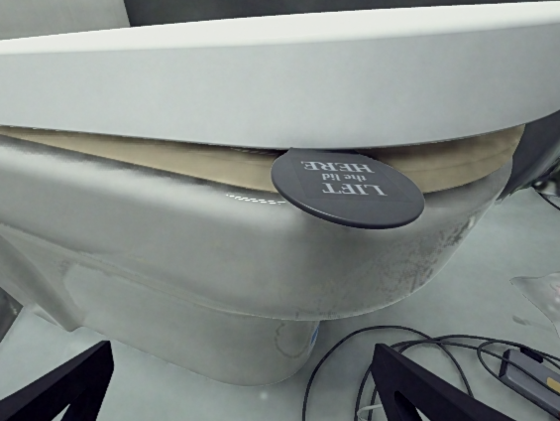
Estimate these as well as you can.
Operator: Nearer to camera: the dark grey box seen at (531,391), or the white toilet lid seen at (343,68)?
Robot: The white toilet lid
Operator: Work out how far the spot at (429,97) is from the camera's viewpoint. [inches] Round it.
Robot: Approx. 4 in
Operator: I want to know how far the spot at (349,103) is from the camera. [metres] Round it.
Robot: Approx. 0.09 m
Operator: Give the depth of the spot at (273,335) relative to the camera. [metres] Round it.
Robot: Approx. 0.30 m
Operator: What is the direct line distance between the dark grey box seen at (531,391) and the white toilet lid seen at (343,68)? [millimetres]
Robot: Approx. 564 mm
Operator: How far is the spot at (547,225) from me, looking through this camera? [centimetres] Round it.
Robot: Approx. 78 cm
